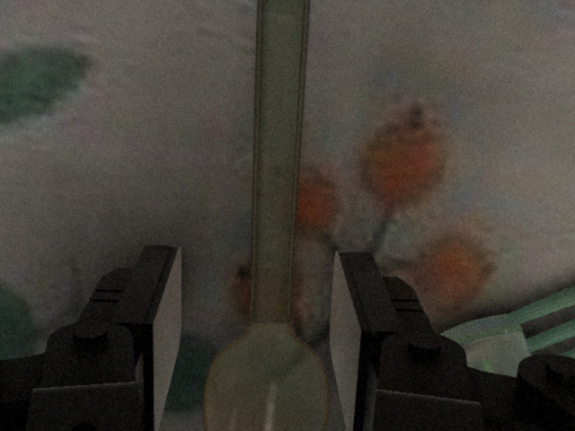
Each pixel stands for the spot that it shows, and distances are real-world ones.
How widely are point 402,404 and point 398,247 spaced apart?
8.9cm

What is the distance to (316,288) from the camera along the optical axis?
180 mm

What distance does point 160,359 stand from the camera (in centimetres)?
13.0

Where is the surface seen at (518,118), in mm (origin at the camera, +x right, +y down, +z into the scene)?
(49, -21, 169)

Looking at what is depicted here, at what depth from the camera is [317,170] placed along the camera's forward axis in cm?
17.1

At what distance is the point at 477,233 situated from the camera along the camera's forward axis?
0.18 metres

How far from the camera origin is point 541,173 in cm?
17.3

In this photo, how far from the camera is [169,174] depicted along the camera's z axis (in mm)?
171

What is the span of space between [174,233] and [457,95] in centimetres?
6.8

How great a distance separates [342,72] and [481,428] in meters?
0.10

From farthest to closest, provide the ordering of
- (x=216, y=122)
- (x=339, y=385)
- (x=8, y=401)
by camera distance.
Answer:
(x=216, y=122), (x=339, y=385), (x=8, y=401)

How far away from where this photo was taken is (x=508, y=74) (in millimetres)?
166

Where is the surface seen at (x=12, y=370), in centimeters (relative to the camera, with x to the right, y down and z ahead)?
(-4.0, 2.2, 11.2)

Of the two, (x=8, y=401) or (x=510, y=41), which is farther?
(x=510, y=41)

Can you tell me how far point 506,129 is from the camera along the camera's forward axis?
0.17 meters

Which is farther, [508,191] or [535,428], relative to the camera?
[508,191]

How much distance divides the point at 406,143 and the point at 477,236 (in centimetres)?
2.7
